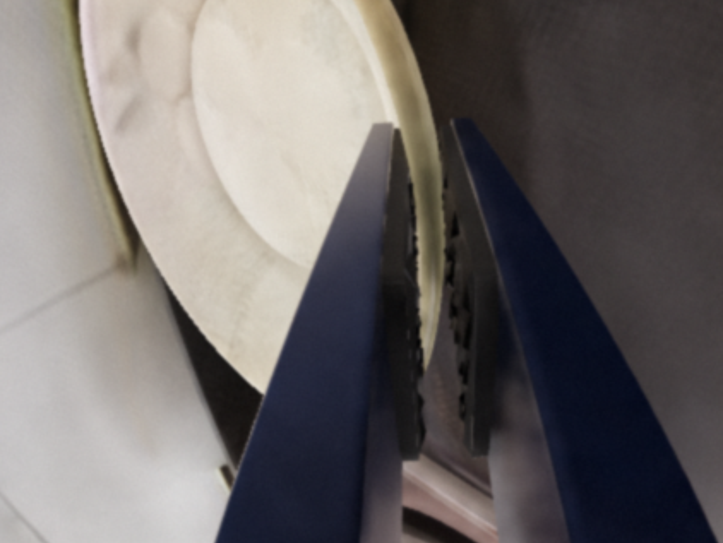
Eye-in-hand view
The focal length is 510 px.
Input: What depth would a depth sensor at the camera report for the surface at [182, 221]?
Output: roughly 19.9 cm
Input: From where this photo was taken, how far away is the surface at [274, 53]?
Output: roughly 12.6 cm
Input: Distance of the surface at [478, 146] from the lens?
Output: roughly 7.0 cm
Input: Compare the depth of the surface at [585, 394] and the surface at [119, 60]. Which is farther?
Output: the surface at [119, 60]
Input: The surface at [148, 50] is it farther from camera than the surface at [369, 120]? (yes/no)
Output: yes
